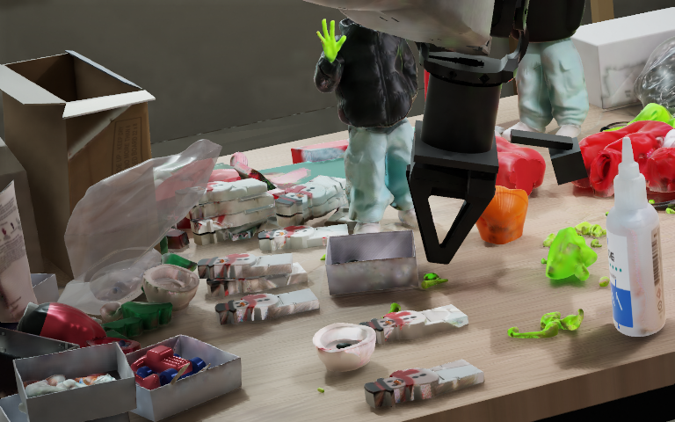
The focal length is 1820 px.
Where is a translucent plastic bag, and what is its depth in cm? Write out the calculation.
Position in the image: (127, 217)
Edge pixels: (85, 192), (163, 237)
Size in pixels = √((163 - 85)² + (237 - 192)²) = 90 px
Actual size ≈ 7.5 cm
Distance from the camera = focal length · actual size / size in pixels = 1820 · 7.5 / 90 = 151.7 cm
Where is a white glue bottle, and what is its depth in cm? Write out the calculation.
Position in the image: (624, 257)
Edge pixels: (629, 177), (640, 336)
Size in pixels = √((640 - 629)² + (336 - 177)²) = 159 px
Actual size ≈ 11.4 cm
Distance from the camera = focal length · actual size / size in pixels = 1820 · 11.4 / 159 = 130.5 cm
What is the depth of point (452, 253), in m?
1.460
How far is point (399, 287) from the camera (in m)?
1.461
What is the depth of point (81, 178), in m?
1.549
